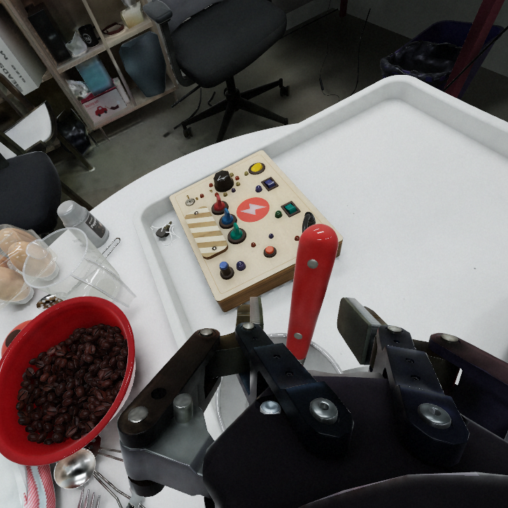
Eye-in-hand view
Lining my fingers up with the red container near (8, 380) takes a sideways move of 28.1 cm to the left.
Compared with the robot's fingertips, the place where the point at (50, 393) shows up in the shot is lower.
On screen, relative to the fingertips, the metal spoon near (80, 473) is lower.
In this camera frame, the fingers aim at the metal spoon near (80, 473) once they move down.
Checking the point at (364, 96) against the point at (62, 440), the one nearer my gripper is the point at (62, 440).
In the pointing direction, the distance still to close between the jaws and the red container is 6.5 cm.
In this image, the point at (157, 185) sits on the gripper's left.
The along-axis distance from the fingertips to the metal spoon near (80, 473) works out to 1.7 cm.
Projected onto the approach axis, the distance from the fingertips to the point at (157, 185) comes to 33.4 cm.
